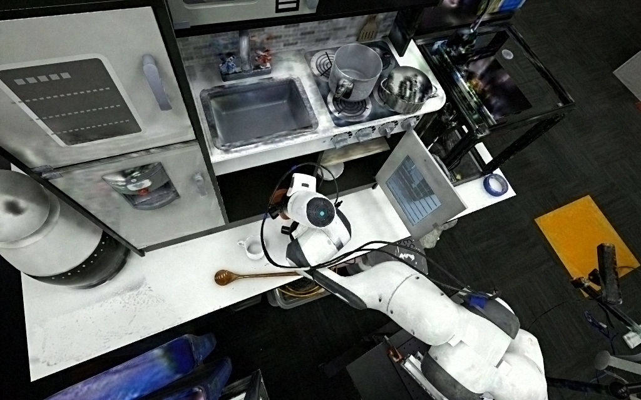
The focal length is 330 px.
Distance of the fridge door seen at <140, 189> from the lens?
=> Roughly 704 millimetres
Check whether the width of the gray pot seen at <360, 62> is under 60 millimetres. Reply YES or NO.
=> NO
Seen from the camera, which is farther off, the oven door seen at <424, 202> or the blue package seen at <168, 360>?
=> The oven door
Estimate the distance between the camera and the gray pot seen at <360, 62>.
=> Roughly 872 millimetres
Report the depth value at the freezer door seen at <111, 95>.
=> Roughly 490 millimetres
